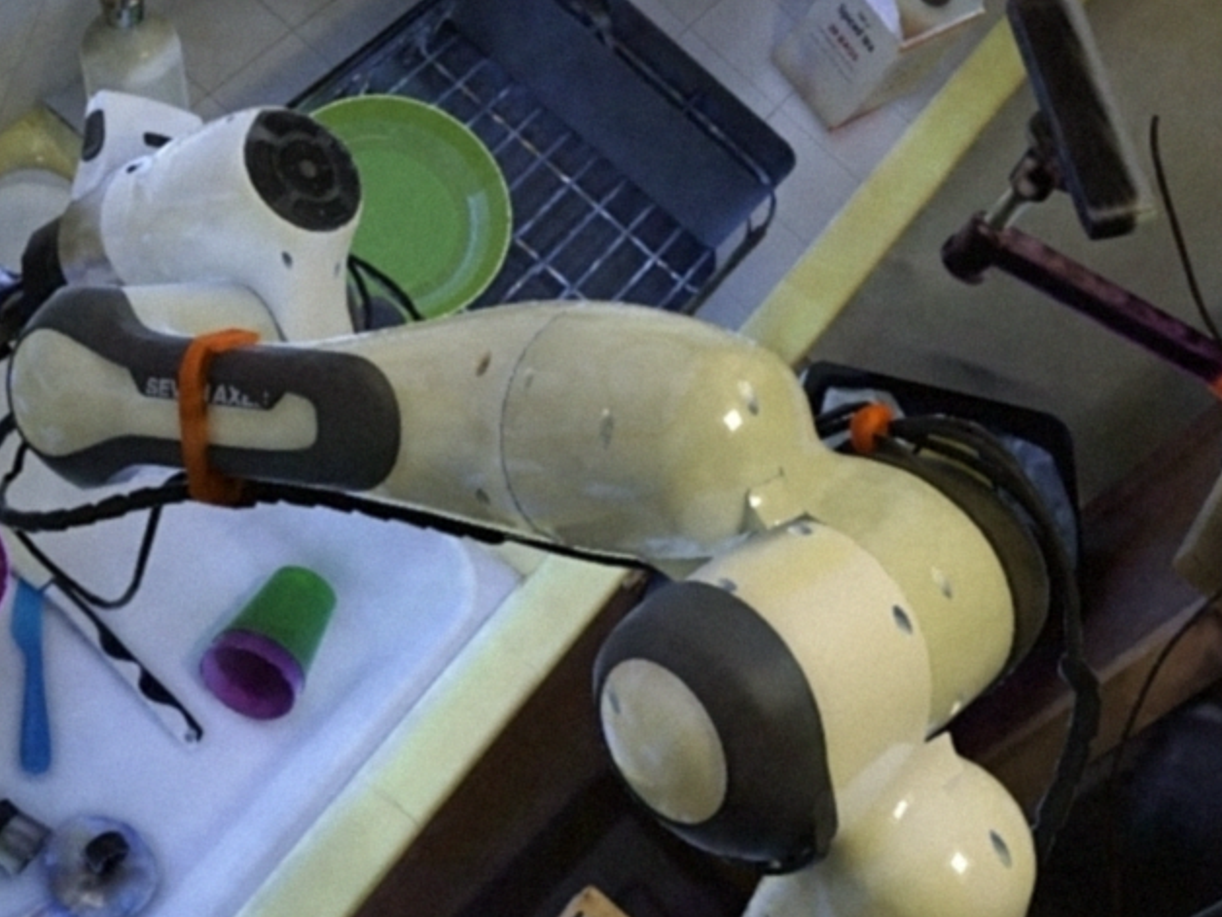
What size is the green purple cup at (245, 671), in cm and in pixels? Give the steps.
Physical size ≈ 7.8 cm
Edges: (206, 651), (297, 697)
Apparent size = √((297 − 206)² + (697 − 651)²) = 102 px
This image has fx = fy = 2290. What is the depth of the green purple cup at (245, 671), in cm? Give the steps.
Depth = focal length × physical size ÷ apparent size = 2290 × 7.8 ÷ 102 = 175.1 cm
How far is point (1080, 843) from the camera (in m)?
2.417
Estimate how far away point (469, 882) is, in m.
2.578
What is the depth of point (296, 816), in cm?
154.9
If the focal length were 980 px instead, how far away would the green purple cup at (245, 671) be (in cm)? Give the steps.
Depth = focal length × physical size ÷ apparent size = 980 × 7.8 ÷ 102 = 74.9 cm
